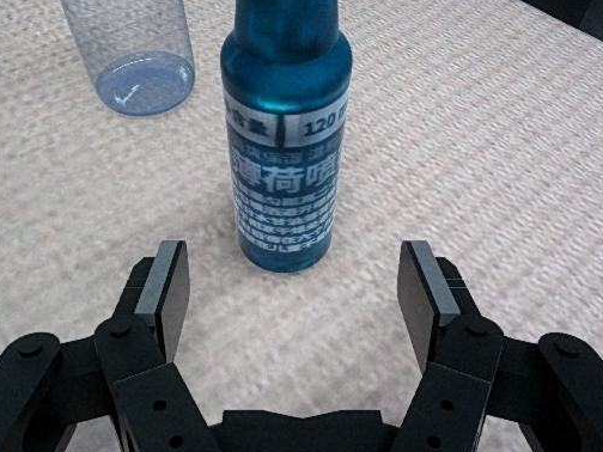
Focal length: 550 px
The spot at (334,84) closer than 230 millimeters to the lens?
[1] Yes [2] No
1

is the spot at (314,429) behind the blue bottle at (291,145) depth-wise
[1] No [2] Yes
1

How far back from the lens is the spot at (263,434)?
[1] 61 millimeters [2] 316 millimeters [3] 106 millimeters [4] 183 millimeters
3

How far from the camera would you say the spot at (237,14) is?
[1] 69 millimeters [2] 691 millimeters [3] 320 millimeters [4] 149 millimeters
4

Is the spot at (310,427) nearer to the camera than the spot at (421,324), or the other way round?
[1] the spot at (310,427) [2] the spot at (421,324)
1

What's the z-distance of the spot at (305,120) from the camera?
[1] 161 millimeters [2] 601 millimeters [3] 250 millimeters [4] 388 millimeters
1

From the blue bottle at (291,145), how far is the spot at (334,84)?
[1] 23 millimeters [2] 11 millimeters
1

